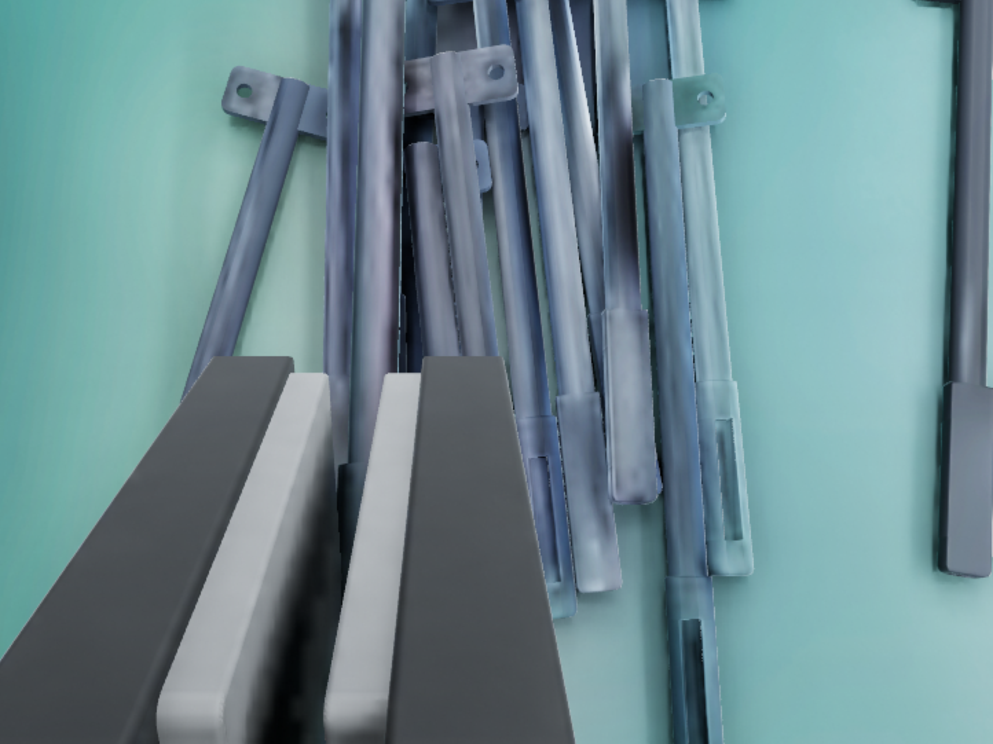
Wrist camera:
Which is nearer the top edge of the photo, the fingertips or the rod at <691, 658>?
the fingertips
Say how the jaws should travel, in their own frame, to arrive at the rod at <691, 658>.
right by 36 mm, down by 34 mm and forward by 18 mm
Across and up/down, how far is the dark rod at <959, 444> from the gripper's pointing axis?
right by 72 mm and down by 14 mm
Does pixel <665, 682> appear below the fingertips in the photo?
yes
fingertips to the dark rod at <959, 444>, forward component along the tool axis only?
35 mm
